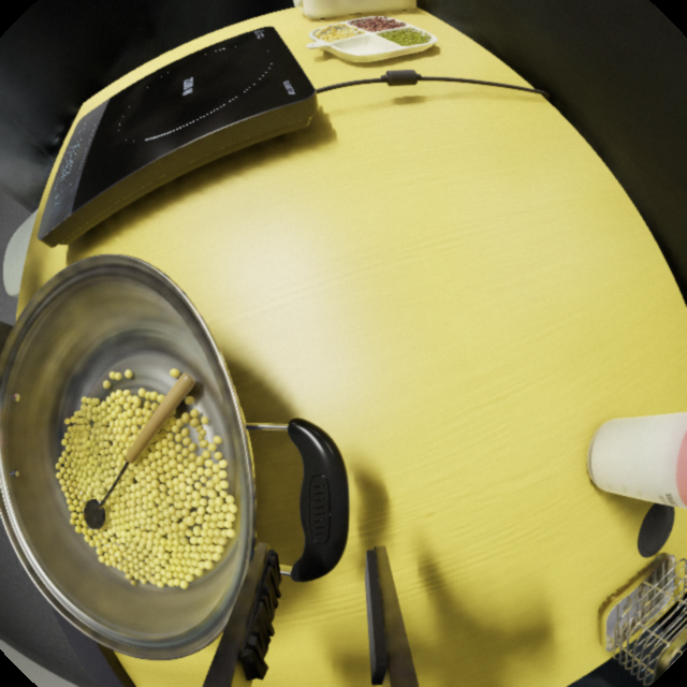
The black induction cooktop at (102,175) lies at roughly 9.3in from the camera.
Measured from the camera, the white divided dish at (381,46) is 12.6in away.
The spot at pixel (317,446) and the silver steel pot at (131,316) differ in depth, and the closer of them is the spot at pixel (317,446).
